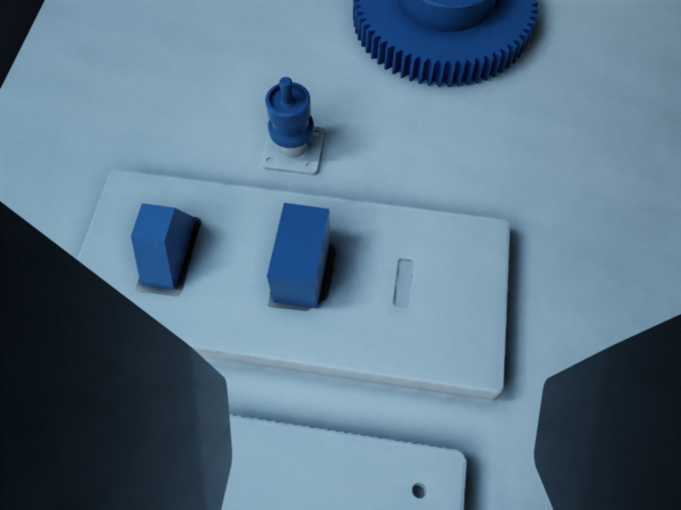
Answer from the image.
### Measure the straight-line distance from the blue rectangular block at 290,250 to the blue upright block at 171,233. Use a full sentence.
The direct distance between the blue rectangular block at 290,250 and the blue upright block at 171,233 works out to 3 cm.

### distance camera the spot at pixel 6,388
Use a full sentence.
The distance from the camera to the spot at pixel 6,388 is 3 cm.

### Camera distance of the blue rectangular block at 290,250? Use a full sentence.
Measured from the camera, the blue rectangular block at 290,250 is 16 cm away.

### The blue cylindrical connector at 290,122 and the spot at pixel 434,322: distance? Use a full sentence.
A straight line from the blue cylindrical connector at 290,122 to the spot at pixel 434,322 would be 7 cm long.

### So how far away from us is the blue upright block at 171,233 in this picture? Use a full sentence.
The depth of the blue upright block at 171,233 is 16 cm.

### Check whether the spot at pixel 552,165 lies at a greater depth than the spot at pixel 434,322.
Yes

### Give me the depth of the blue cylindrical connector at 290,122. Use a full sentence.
The blue cylindrical connector at 290,122 sits 18 cm from the camera.

